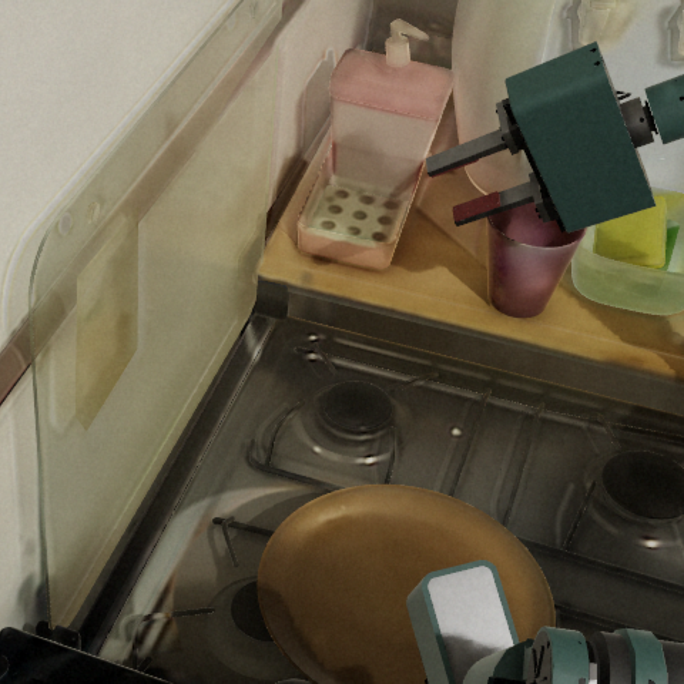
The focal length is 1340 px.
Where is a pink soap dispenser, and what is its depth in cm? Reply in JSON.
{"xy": [337, 205], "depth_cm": 142.9}
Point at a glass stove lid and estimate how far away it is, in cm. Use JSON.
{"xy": [117, 338], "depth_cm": 99.1}
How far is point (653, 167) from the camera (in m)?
1.47
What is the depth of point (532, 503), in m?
1.24
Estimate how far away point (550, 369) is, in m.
1.98
